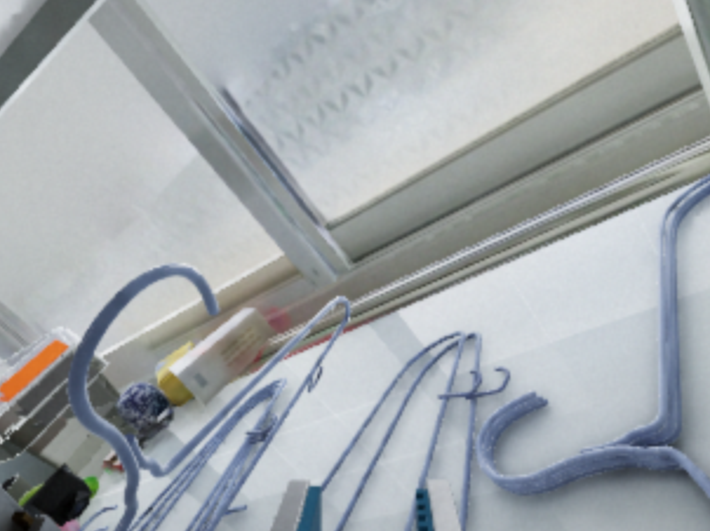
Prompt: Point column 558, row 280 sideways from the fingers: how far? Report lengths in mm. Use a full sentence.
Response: The off-center distance of point column 558, row 280 from the gripper centerline is 161 millimetres to the right.

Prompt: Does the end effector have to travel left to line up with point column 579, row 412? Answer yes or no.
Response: no

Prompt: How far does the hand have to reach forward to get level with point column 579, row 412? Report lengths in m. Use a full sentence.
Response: Looking down the gripper's axis, the fingertips are behind point column 579, row 412 by 0.172 metres.

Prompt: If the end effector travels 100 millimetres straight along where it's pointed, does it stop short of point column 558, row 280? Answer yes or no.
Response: yes

